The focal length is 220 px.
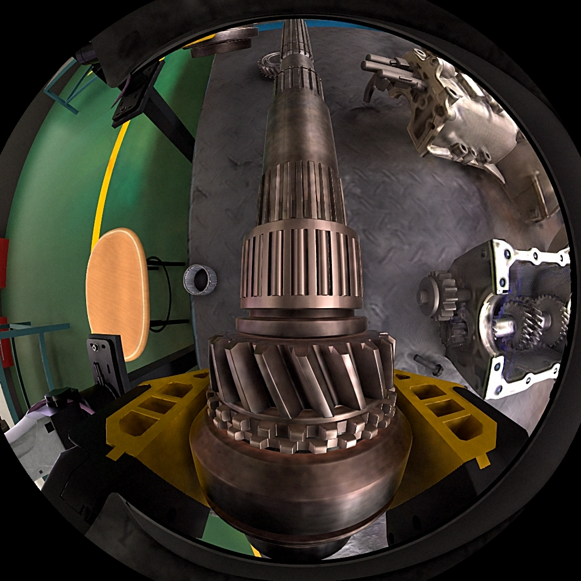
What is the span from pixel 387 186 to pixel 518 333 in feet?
0.738

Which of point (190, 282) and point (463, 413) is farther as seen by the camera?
point (190, 282)

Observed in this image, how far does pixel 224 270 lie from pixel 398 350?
0.213 m

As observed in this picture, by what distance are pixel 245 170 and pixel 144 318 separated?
521 millimetres

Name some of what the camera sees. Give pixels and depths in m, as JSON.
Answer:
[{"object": "long gear shaft", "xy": [301, 362], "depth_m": 0.038}, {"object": "wooden stool", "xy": [120, 246], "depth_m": 0.540}, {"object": "small needle bearing cage", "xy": [188, 286], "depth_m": 0.220}]

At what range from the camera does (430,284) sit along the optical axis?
0.169m

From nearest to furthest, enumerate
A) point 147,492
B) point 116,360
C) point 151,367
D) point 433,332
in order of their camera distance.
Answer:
point 147,492
point 433,332
point 116,360
point 151,367

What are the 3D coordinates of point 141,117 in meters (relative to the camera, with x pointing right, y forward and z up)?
(-1.118, 1.019, 1.301)

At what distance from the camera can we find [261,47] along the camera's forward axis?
23.4 cm

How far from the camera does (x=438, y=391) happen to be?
60mm

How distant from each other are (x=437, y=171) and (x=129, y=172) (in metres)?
1.576

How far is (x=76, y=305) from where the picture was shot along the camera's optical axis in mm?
1032

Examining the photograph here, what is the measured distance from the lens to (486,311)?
0.461ft

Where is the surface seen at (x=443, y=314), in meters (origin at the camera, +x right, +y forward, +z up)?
(0.135, 0.162, -0.021)

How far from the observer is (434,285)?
165 mm

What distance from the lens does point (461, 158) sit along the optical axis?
6.74 inches

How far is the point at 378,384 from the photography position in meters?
0.043

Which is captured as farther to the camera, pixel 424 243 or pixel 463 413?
pixel 424 243
